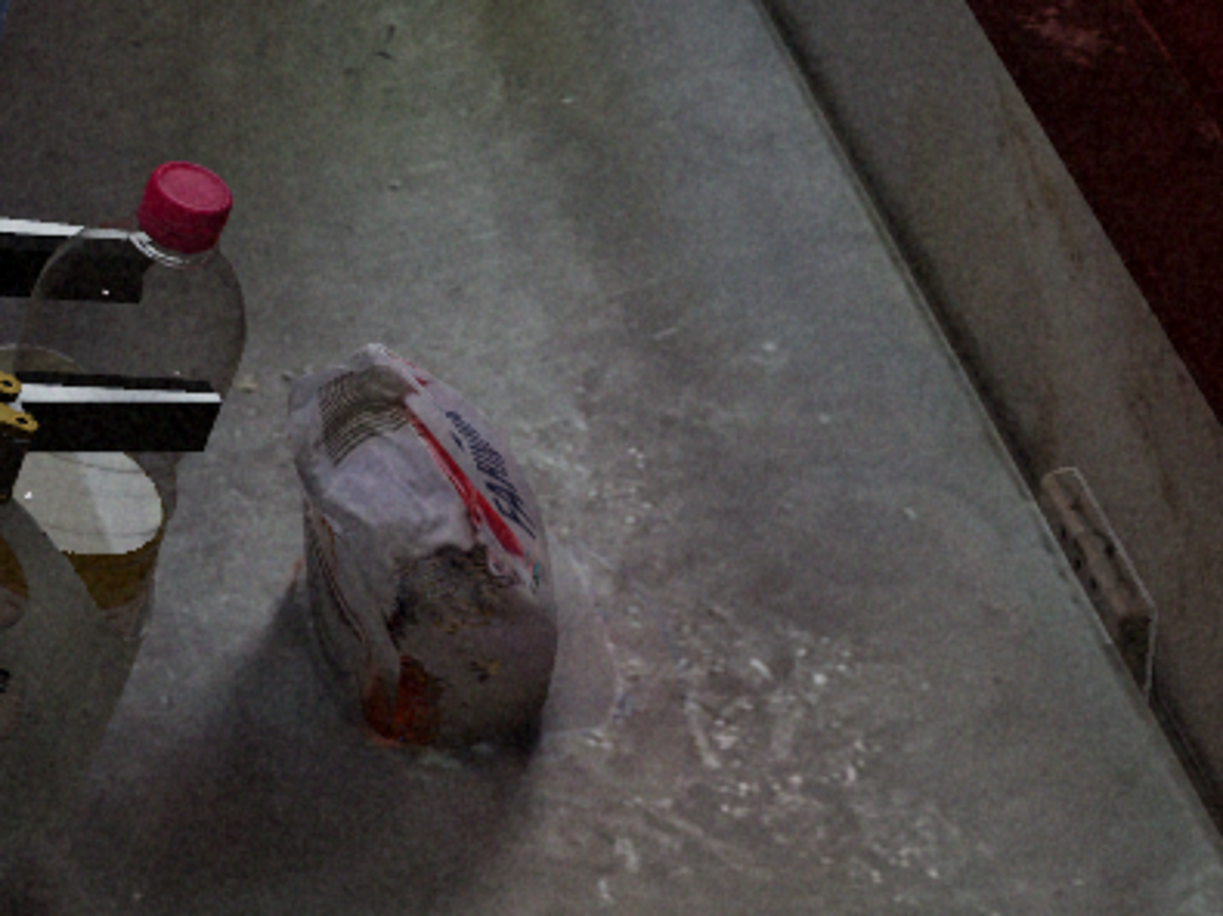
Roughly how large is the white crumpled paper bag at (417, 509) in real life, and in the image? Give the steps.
Real size ≈ 14.2 cm
Edge pixels: (392, 353), (457, 748)
Size in pixels = √((457 - 392)² + (748 - 353)²) = 400 px
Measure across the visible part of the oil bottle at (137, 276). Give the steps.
Real size ≈ 6.5 cm
Edge pixels: (126, 376), (150, 176)
Size in pixels = √((150 - 126)² + (376 - 176)²) = 201 px
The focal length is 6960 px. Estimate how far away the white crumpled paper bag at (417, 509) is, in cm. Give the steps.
Distance from the camera = focal length × real size / size in pixels = 6960 × 14.2 / 400 = 247.1 cm
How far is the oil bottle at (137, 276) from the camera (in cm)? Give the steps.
Distance from the camera = focal length × real size / size in pixels = 6960 × 6.5 / 201 = 225.1 cm
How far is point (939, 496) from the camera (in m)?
2.559
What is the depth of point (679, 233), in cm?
266.6
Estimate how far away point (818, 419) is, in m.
2.589
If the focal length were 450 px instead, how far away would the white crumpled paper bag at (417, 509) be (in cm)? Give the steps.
Distance from the camera = focal length × real size / size in pixels = 450 × 14.2 / 400 = 16.0 cm
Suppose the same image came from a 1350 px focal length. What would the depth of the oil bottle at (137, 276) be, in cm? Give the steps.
Distance from the camera = focal length × real size / size in pixels = 1350 × 6.5 / 201 = 43.7 cm
